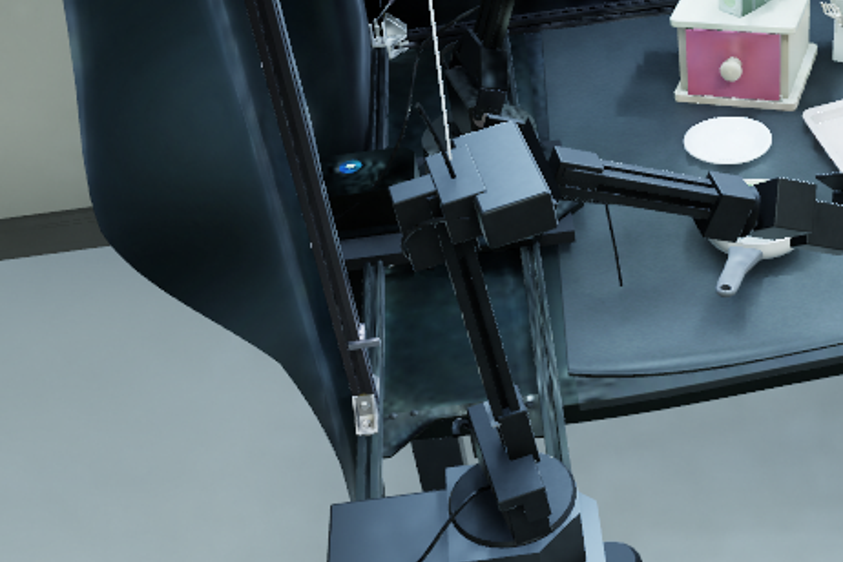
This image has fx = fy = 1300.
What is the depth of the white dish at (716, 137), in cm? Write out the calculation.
Actual span ≈ 10.0 cm
Edge pixels: (684, 140), (771, 140)
Apparent span = 771 − 684 = 87 px
Depth = focal length × actual span / apparent span = 1300 × 10.0 / 87 = 149.4 cm
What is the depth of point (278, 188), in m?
1.055
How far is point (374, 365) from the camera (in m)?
1.250
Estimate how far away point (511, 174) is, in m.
0.799
